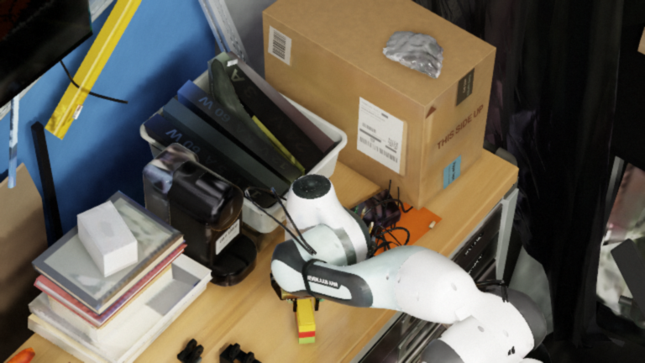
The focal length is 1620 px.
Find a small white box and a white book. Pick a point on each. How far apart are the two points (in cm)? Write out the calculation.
Small white box: at (108, 226), depth ≈ 302.5 cm
White book: at (152, 321), depth ≈ 309.5 cm
Gap across the image ≈ 19.8 cm
Depth gap = 309.5 − 302.5 = 7.0 cm
Total distance = √(gap across the image² + depth gap²) = √(19.8² + 7.0²) = 21.0 cm
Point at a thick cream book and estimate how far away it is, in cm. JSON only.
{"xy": [70, 316], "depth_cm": 306.5}
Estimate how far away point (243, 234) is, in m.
3.265
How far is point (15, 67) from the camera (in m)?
2.902
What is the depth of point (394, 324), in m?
3.273
